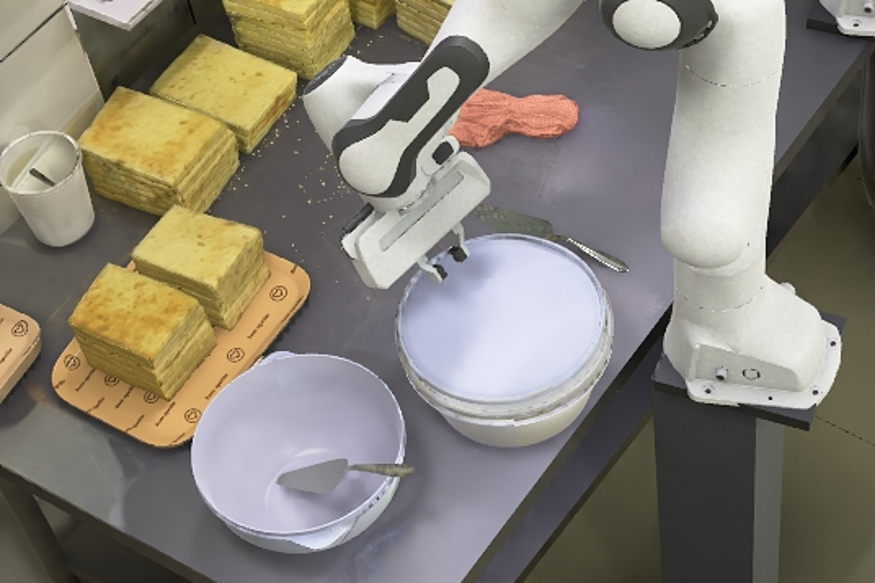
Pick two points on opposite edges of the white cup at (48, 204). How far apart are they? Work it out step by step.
Real size ~ 16.1 cm
Opposite edges: (33, 132), (57, 246)
Apparent size = sqrt((57 - 33)**2 + (246 - 132)**2) = 116 px
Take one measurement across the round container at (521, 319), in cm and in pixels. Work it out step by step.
Real size ~ 26.2 cm
Opposite edges: (395, 319), (605, 319)
Apparent size = 605 - 395 = 210 px
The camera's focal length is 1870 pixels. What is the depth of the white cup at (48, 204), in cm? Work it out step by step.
Depth = focal length * real size / apparent size = 1870 * 16.1 / 116 = 259.5 cm
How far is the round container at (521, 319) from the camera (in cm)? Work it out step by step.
Depth = focal length * real size / apparent size = 1870 * 26.2 / 210 = 233.3 cm
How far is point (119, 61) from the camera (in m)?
3.050
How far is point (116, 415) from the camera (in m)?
2.422
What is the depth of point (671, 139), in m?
2.067
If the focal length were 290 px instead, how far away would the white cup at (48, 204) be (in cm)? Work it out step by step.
Depth = focal length * real size / apparent size = 290 * 16.1 / 116 = 40.2 cm
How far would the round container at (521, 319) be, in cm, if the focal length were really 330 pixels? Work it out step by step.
Depth = focal length * real size / apparent size = 330 * 26.2 / 210 = 41.2 cm
